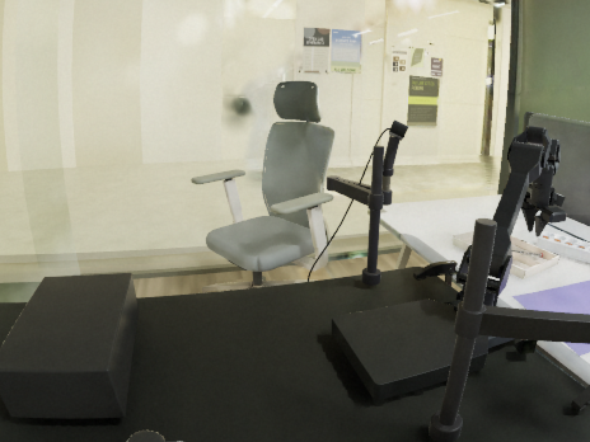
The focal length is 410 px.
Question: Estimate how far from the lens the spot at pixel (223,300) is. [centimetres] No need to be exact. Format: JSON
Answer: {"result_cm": 87}

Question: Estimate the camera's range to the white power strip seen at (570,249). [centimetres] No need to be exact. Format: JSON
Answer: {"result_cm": 102}

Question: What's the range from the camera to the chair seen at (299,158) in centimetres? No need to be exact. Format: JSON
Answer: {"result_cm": 210}

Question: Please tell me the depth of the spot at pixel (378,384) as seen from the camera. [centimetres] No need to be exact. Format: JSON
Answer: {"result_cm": 54}

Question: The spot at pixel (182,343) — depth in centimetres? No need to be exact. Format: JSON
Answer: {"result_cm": 72}

